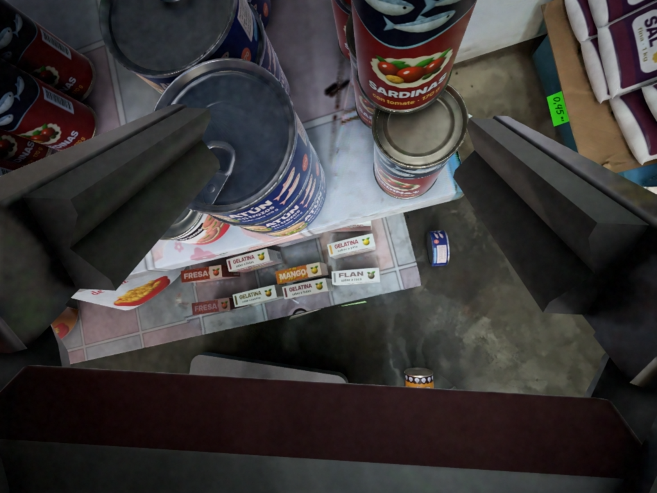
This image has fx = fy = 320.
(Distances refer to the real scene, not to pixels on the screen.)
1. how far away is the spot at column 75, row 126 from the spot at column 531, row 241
37.9 cm
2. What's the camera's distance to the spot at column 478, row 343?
79.2 cm
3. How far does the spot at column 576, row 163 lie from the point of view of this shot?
6.4 cm
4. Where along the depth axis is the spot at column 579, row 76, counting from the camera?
63.9 cm
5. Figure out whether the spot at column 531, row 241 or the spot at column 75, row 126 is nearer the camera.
The spot at column 531, row 241
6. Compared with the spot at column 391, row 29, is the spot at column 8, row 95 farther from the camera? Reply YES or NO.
YES
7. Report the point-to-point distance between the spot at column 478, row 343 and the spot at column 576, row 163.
83.8 cm
